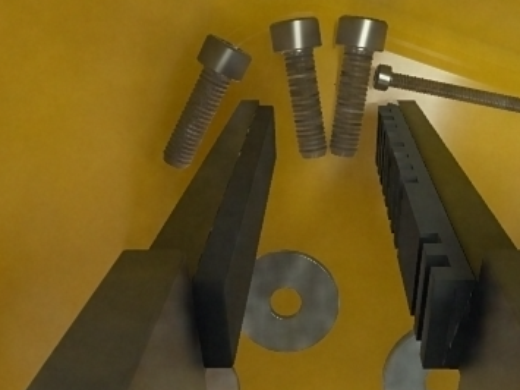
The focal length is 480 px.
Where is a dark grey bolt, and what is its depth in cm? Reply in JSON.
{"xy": [217, 60], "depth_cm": 9.3}
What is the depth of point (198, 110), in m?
0.097
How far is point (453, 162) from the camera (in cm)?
6.9
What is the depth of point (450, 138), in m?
0.105
